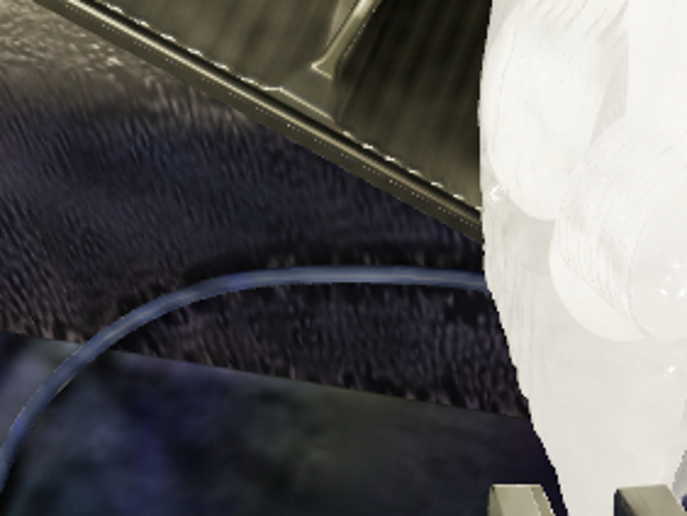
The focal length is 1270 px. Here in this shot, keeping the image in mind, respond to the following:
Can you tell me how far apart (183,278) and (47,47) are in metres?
0.121

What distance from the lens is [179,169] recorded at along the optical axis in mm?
474

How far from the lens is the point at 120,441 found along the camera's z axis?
21.52 inches

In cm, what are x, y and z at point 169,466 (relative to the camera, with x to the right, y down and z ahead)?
(-7.4, 8.8, 53.5)

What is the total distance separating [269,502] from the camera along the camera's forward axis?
0.518m

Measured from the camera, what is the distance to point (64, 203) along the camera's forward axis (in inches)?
20.04

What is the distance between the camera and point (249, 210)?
18.93 inches

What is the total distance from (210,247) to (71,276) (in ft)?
0.257

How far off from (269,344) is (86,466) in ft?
0.309

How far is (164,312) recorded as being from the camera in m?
0.528

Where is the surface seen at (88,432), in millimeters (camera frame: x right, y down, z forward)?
(-111, 76, 552)

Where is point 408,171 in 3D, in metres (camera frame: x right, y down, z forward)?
(0.017, -0.022, 0.333)

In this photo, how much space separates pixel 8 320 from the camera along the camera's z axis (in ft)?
1.931

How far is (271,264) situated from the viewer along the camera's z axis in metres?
0.502

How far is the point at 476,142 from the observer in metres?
0.341
